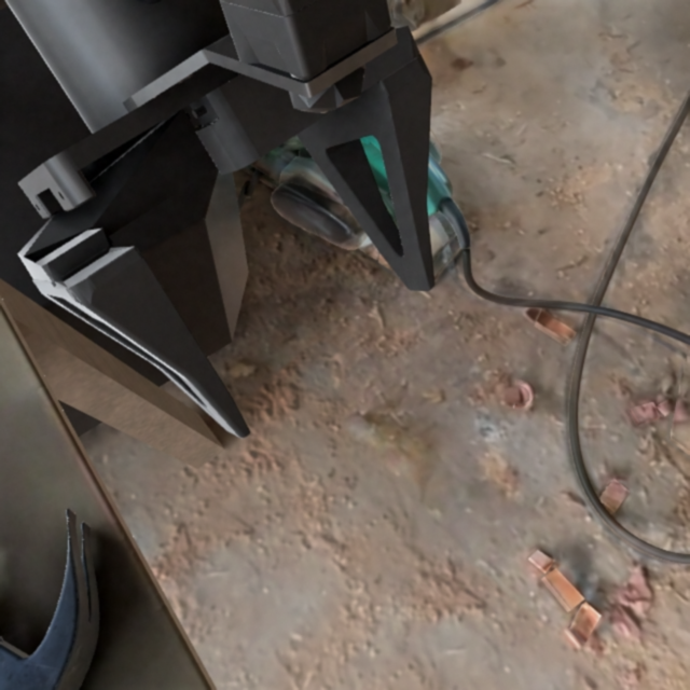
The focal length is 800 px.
The camera is separated from the black power cord at 594,499 by 78.3cm.
The camera sees the surface at 185,173 at a depth of 26.0cm.
The surface at 78,642 appears at a camera distance of 29.6cm.
The estimated distance from the black power cord at 594,499 to the surface at 78,642 is 59.9cm.
Between the surface at 95,311 and the surface at 35,258, the one that lies farther from the camera is the surface at 35,258.
The surface at 275,173 is at a depth of 94.9cm.
